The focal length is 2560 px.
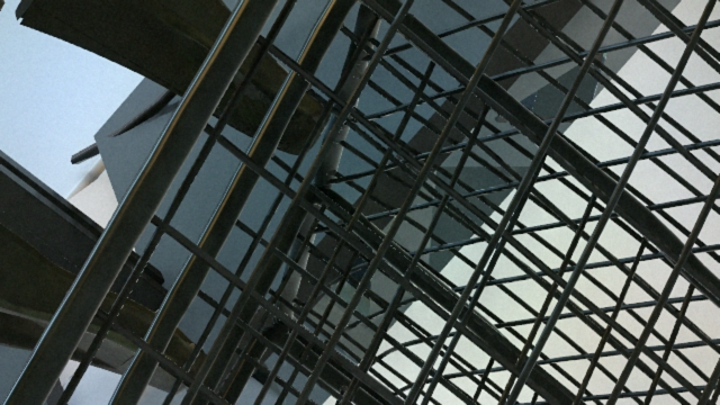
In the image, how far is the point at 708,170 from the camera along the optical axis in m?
0.328

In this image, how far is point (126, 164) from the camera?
0.989 metres

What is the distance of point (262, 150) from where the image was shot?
15.21 inches

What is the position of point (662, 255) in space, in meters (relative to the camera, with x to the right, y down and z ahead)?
(0.053, 0.009, 0.445)

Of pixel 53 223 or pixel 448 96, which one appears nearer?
pixel 448 96

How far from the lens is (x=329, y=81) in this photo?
34.58 inches

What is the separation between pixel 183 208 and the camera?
2.987ft

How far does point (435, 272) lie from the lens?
0.497 meters

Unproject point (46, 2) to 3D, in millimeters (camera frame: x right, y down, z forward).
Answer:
(-67, -43, 545)

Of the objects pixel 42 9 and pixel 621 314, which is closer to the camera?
pixel 42 9

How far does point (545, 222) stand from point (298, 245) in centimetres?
25.2

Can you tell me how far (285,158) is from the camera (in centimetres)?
86.6

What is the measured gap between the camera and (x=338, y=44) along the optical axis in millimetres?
894

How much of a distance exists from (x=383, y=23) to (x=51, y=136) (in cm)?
29.7

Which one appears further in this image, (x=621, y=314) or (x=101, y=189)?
(x=101, y=189)

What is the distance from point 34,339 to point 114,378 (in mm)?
371

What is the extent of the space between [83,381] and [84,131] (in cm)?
20.6

